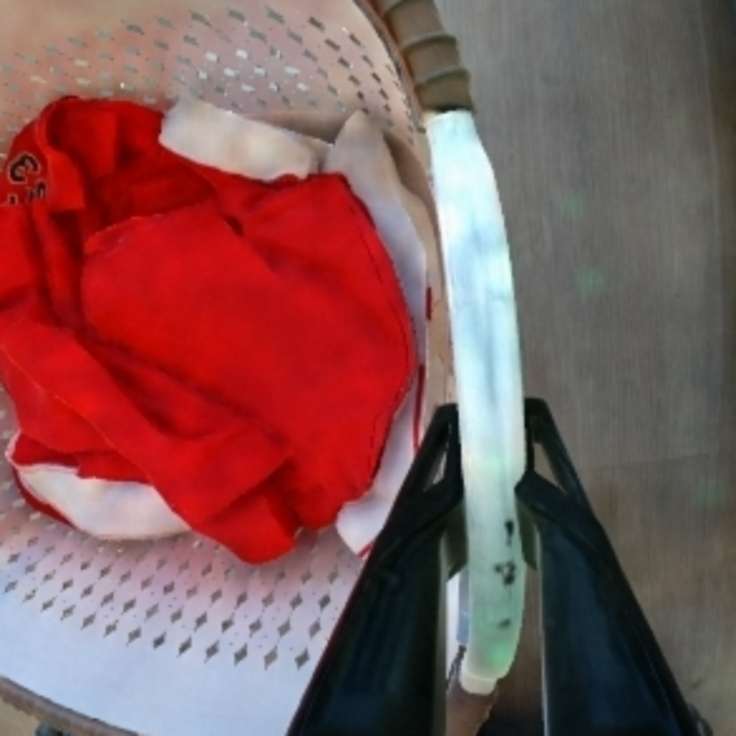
farther object (the red clothing at (207, 346) | the laundry basket at (8, 3)) = red clothing
farther object (the spot at (591, 41) | the white clothing at (268, 144)) = spot at (591, 41)
farther object (the spot at (722, 28) | the spot at (361, 333)) = spot at (722, 28)
farther object (the spot at (545, 434) | the spot at (376, 414)) = spot at (376, 414)
farther object (the spot at (381, 117) | the spot at (535, 487)) = spot at (381, 117)
estimated 3D distance, the red clothing at (207, 346) to the white clothing at (268, 144) (m) = 0.078
range the laundry basket at (8, 3) to the spot at (591, 41) (m) = 0.317
the spot at (376, 414) ↔ the spot at (545, 434) distance (m) = 0.106
